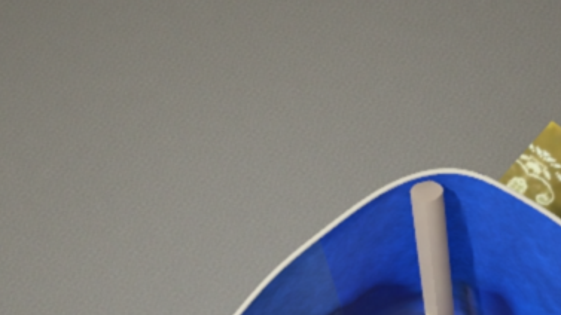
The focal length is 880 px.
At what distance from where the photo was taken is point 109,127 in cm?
185.5

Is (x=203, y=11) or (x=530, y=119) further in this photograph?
(x=203, y=11)

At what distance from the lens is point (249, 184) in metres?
1.743

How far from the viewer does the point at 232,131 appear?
1795 millimetres

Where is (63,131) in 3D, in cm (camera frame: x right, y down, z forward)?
(-43.8, -5.3, 187.2)

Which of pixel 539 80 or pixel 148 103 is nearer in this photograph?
pixel 539 80

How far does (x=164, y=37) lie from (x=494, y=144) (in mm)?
734

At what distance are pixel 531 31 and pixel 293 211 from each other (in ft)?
1.979

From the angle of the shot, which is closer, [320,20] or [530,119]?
[530,119]

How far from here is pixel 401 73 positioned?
1.771 m

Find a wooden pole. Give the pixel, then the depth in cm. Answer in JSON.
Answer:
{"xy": [426, 201], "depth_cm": 92.5}

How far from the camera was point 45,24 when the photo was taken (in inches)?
78.15

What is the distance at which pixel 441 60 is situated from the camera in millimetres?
1765

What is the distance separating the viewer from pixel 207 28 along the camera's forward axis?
190.1cm

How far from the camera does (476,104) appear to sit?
1712 millimetres

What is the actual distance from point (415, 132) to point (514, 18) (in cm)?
32.2

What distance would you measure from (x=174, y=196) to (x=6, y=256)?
0.341 metres

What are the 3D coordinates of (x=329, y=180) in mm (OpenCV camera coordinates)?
(95, 45, 1713)
